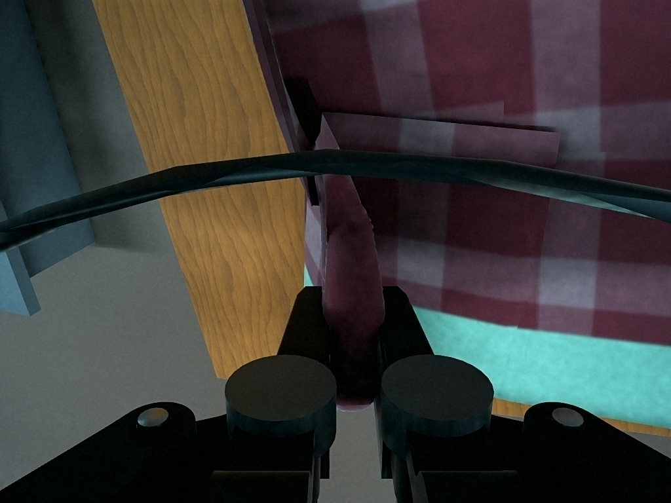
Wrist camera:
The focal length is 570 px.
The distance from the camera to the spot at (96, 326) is 42 cm.
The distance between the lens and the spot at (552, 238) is 15 cm.
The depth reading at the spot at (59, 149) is 34 cm.
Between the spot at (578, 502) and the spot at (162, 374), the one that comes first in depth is the spot at (578, 502).
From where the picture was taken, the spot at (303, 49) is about 15 cm away.
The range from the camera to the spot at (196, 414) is 42 cm.
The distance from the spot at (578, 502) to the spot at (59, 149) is 35 cm.
